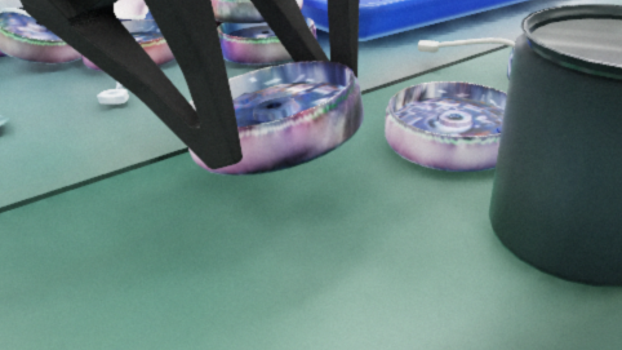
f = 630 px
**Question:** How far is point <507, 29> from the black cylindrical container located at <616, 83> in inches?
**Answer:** 11.0 inches

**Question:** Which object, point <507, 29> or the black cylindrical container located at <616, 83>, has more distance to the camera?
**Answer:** point <507, 29>

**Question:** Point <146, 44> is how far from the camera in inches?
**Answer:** 15.1 inches

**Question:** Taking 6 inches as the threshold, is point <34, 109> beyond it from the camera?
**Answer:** yep

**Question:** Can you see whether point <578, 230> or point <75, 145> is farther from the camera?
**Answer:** point <75, 145>

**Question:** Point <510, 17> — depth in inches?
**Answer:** 18.3 inches

